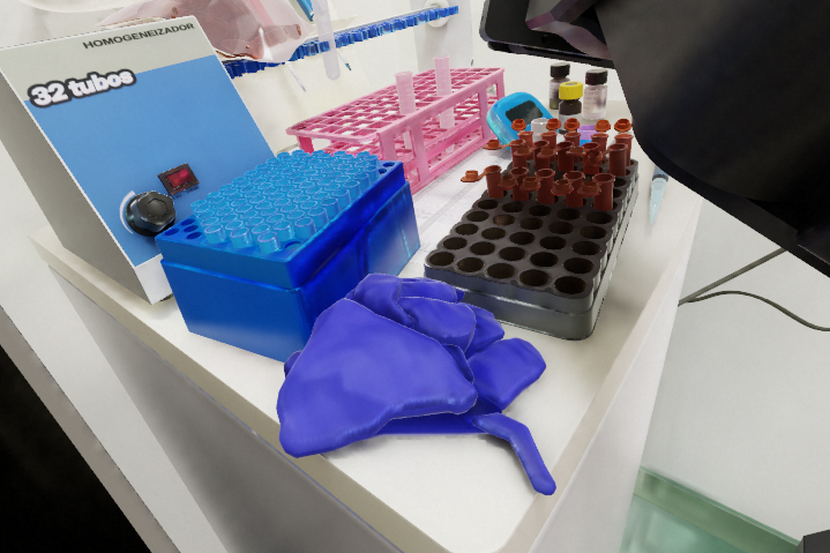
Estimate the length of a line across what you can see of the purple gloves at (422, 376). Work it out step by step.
Real size ≈ 10.7 cm
Opposite edges: (289, 357), (522, 391)
Size in the image = √((522 − 289)² + (391 − 357)²) = 235 px
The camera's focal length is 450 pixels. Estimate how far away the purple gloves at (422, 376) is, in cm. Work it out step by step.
Distance from the camera = focal length × real size ÷ size in the image = 450 × 10.7 ÷ 235 = 20.5 cm
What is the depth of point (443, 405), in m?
0.177
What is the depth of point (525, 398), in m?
0.200
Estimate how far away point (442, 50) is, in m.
0.662
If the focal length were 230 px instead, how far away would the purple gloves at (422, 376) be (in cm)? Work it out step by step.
Distance from the camera = focal length × real size ÷ size in the image = 230 × 10.7 ÷ 235 = 10.5 cm
